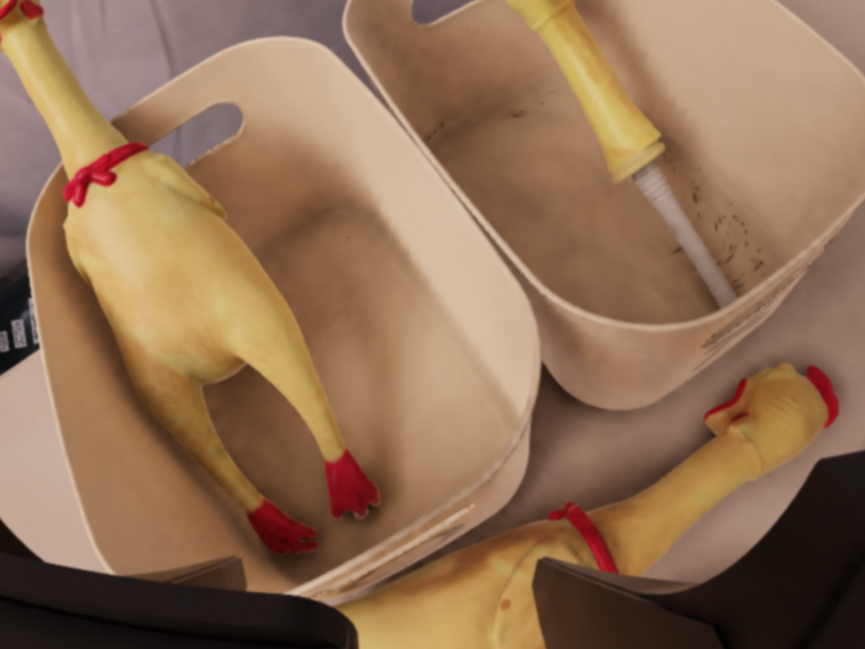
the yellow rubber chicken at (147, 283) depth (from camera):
10.7 inches
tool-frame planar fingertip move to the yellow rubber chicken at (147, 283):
left 4.3 inches, up 0.6 inches
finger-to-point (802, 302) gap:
11.5 inches
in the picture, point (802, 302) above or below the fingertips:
above
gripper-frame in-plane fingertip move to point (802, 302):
right 9.3 inches, down 0.4 inches
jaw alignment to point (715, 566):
right 6.3 inches, down 4.3 inches
